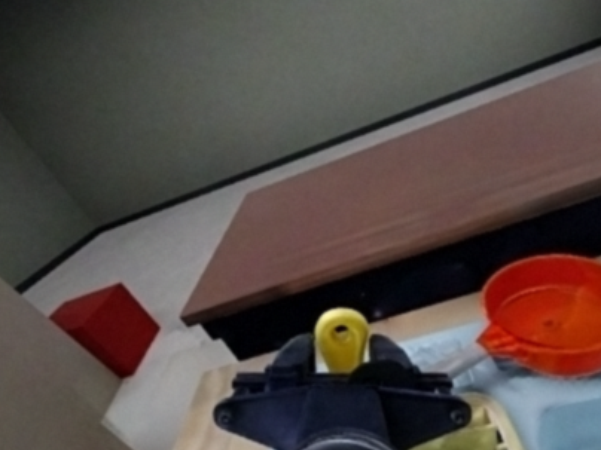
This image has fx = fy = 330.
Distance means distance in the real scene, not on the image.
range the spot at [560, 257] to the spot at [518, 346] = 4 inches
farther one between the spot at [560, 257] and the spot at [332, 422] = The spot at [560, 257]
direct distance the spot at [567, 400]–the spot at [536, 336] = 2 inches
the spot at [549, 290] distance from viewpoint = 9 inches
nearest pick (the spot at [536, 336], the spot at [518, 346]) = The spot at [518, 346]
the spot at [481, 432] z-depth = 7 inches
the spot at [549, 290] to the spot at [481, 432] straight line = 5 inches
